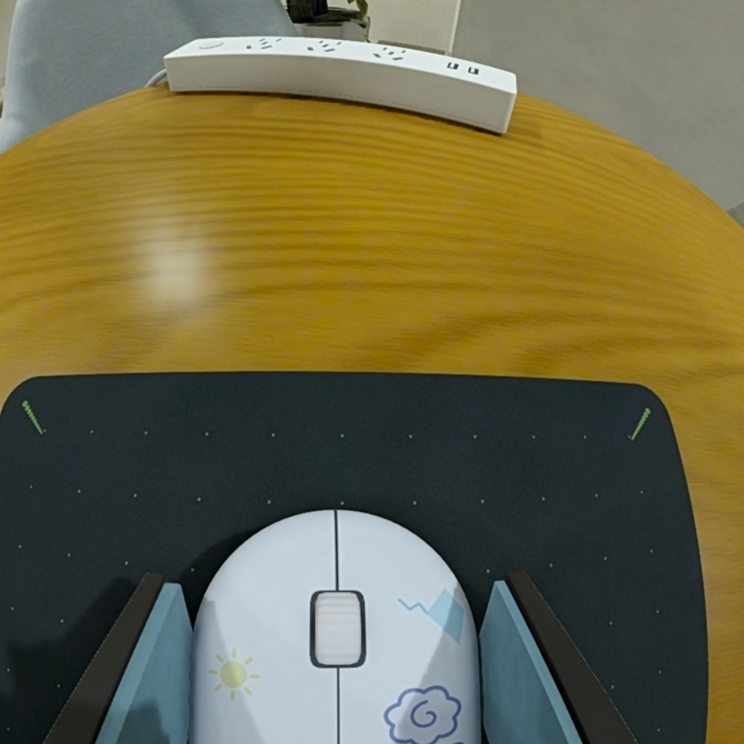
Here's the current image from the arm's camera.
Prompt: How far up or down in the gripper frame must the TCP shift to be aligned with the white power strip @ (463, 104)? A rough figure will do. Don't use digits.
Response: up eighteen centimetres

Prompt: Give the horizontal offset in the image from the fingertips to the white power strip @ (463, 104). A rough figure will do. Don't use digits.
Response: right eight centimetres

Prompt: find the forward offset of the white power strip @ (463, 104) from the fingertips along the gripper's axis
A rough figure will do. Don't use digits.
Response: nineteen centimetres

